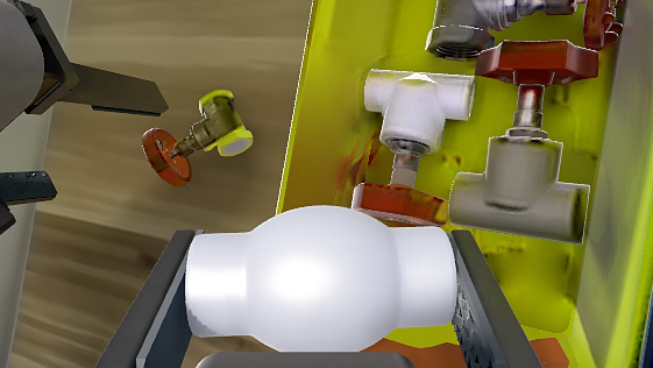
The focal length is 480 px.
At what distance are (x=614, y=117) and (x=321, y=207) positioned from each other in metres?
0.206

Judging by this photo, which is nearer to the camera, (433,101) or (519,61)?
(519,61)

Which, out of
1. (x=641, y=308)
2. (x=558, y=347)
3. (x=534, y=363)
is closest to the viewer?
(x=534, y=363)

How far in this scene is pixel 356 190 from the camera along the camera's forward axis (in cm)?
29.0

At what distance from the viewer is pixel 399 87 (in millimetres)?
292

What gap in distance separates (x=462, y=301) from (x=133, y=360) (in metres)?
0.081

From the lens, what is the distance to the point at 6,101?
18.0 cm

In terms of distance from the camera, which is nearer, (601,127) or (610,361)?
(610,361)

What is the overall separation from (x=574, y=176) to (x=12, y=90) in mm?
281

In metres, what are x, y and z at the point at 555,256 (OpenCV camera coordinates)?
(0.134, 0.043, 0.281)

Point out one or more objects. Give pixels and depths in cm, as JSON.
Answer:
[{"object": "white stop valve", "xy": [413, 125], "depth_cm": 28.2}, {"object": "brass valve", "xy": [222, 128], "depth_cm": 35.8}, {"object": "grey plastic stop valve", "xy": [499, 192], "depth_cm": 26.2}]

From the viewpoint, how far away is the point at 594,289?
246mm

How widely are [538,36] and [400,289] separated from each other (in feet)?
0.767

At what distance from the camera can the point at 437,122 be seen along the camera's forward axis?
0.286 m

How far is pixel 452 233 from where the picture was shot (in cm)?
14.7

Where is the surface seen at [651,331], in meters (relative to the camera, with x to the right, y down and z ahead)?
(0.133, 0.060, 0.195)

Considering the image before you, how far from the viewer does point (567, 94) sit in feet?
0.938

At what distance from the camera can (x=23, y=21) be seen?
186mm
